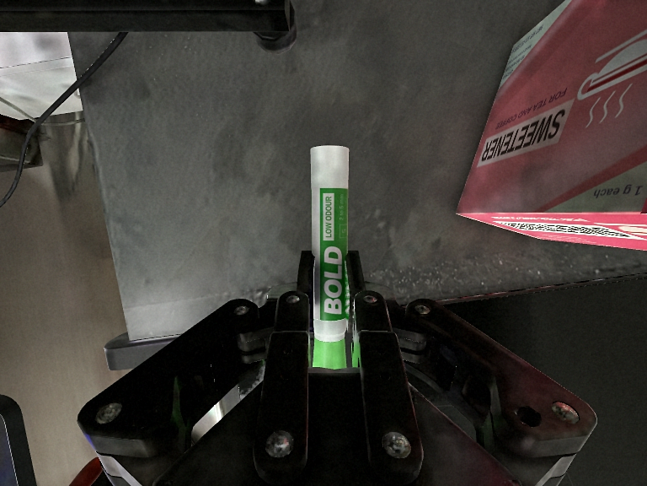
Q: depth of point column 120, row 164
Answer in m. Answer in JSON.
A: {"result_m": 0.249}
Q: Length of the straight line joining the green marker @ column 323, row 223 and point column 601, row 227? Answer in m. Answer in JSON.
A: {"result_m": 0.117}
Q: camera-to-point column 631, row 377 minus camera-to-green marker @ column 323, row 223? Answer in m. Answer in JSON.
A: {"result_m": 0.094}
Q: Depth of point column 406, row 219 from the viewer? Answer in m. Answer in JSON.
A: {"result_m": 0.248}
